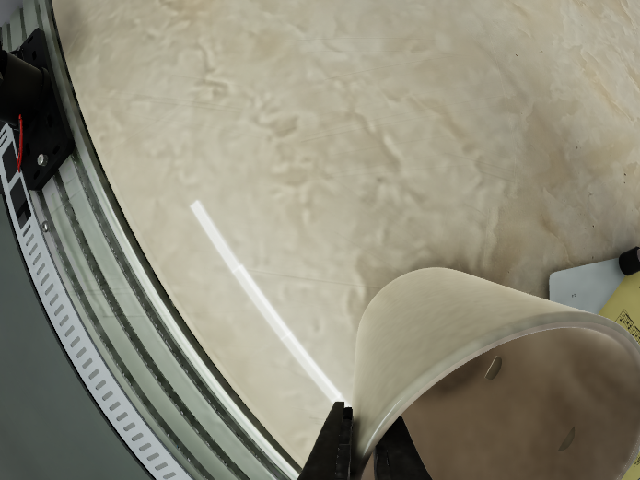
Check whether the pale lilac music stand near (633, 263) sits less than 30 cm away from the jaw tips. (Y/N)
Y.

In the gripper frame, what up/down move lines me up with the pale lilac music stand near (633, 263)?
Down 2.1 cm.

